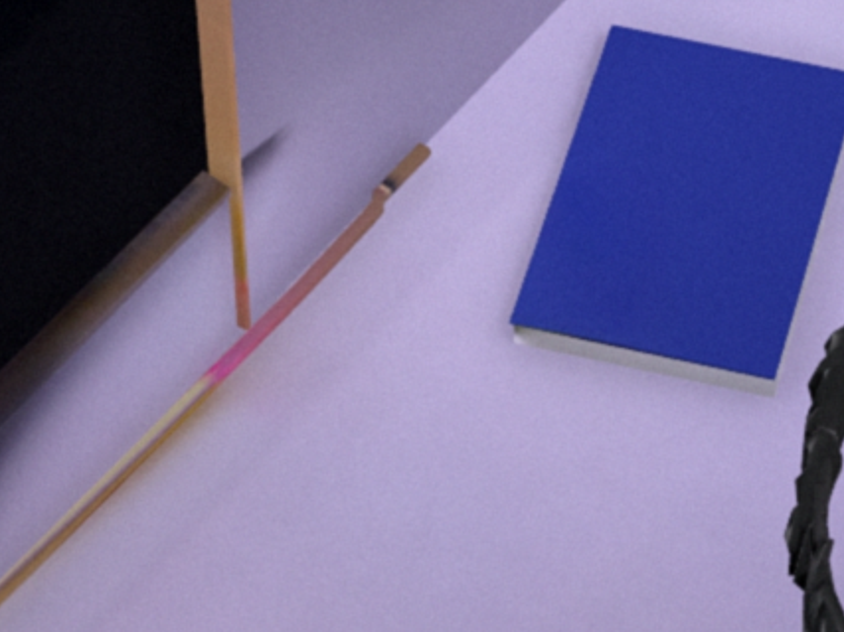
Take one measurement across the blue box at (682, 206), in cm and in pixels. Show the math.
Actual span ≈ 6.3 cm
Endpoints: (561, 172), (817, 244)
Apparent span = √((817 − 561)² + (244 − 172)²) = 266 px
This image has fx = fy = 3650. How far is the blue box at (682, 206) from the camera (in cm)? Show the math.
Depth = focal length × actual span / apparent span = 3650 × 6.3 / 266 = 86.4 cm
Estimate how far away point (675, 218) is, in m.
0.855
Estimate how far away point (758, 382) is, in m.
0.831
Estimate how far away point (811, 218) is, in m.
0.855
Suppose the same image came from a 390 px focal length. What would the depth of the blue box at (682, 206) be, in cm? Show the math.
Depth = focal length × actual span / apparent span = 390 × 6.3 / 266 = 9.2 cm
